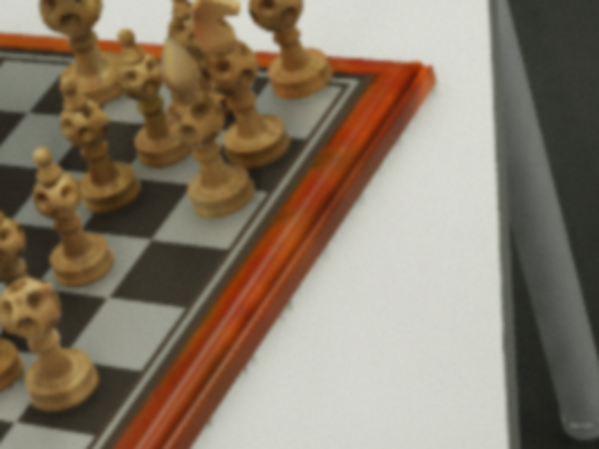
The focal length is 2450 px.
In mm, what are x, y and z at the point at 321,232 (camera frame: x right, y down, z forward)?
(10, 3, 1070)

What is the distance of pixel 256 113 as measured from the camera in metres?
1.101

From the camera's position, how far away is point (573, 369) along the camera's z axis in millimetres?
1968

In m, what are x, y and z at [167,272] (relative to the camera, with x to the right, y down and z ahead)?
(-0.057, 0.021, 1.060)

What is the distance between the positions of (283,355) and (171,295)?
2.27 inches

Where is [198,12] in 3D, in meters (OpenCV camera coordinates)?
(-0.044, -0.092, 1.064)

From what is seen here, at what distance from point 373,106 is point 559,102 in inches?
50.72

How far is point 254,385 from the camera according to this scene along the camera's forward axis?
3.335 ft

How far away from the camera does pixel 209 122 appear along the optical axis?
1055 mm

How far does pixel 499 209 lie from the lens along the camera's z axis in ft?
3.502

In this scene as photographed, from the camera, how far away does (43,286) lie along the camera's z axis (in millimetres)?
983

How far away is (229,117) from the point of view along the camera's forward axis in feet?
3.744

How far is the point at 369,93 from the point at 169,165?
0.320ft

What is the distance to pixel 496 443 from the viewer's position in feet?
3.126

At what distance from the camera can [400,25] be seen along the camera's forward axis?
3.935 feet
